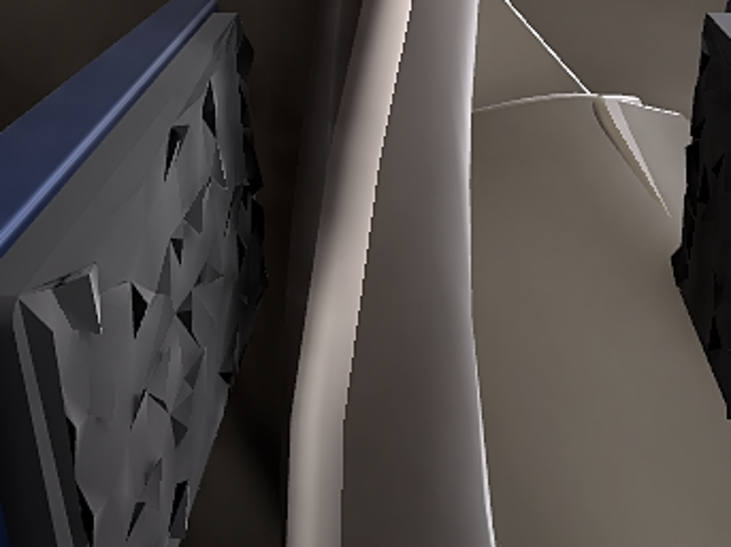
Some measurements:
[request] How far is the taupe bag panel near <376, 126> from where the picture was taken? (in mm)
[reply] Roughly 73 millimeters from the viewpoint.
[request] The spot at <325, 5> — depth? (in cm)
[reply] Looks like 21.8 centimeters.
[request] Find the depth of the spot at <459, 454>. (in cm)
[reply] 8.7 centimeters.
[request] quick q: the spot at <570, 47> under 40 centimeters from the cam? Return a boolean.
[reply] True
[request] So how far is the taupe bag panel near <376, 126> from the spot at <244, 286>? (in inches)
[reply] approx 0.8 inches
